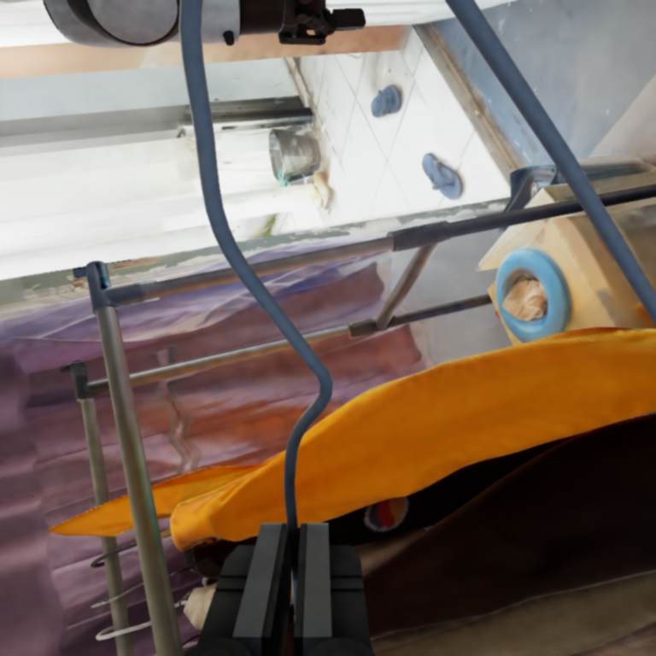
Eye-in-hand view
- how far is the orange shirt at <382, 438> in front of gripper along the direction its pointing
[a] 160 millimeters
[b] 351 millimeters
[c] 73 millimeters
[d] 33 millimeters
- [b] 351 millimeters
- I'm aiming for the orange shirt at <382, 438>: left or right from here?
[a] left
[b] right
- [b] right
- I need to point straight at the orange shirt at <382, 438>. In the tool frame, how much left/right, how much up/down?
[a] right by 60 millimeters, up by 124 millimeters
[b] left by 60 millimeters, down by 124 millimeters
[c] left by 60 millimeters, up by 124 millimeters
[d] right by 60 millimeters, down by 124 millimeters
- [d] right by 60 millimeters, down by 124 millimeters
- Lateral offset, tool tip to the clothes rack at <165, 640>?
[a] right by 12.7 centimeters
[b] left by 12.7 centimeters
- [b] left by 12.7 centimeters
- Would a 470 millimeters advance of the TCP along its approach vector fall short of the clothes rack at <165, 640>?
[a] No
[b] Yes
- [a] No
